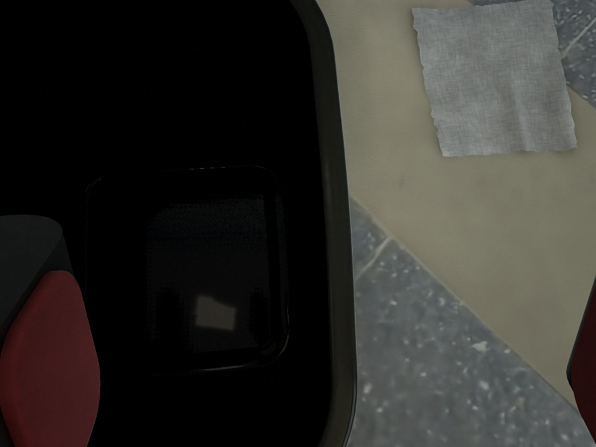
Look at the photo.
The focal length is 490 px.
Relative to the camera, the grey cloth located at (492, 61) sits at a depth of 42.8 centimetres.
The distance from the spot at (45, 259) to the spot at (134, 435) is 19.9 centimetres.
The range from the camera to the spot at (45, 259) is 8.5 centimetres.
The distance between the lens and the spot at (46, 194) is 36.0 centimetres.
